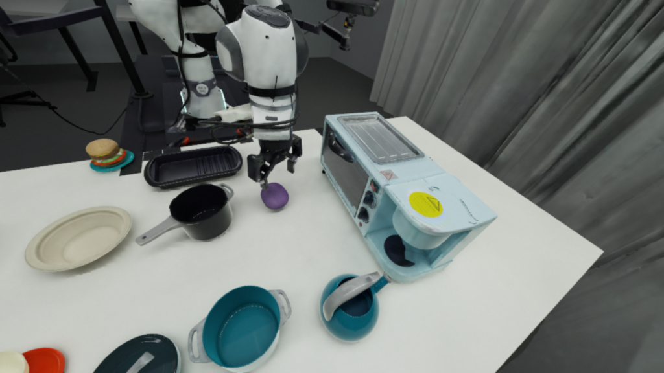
Is the grey griddle tray at (384,144) more distant from the camera than 43 centimetres?
Yes.
Between the teal pot at (226,333) and the teal kettle at (353,300), which is nearer the lens?
The teal pot.
Estimate the distance from the camera to point (403,117). (in centimeters)
Approximately 119.2 centimetres.
distance the teal pot at (226,333) and the beige bowl at (66,245)
(in centimeters)
Approximately 40.5 centimetres.
Is the light blue toaster oven at (384,206) or is the black saucepan at (211,205) the farther one from the camera?
The black saucepan.
What distance separates the black ridged baking tray at (157,171) from the camera (centimeters)?
Approximately 64.5 centimetres.
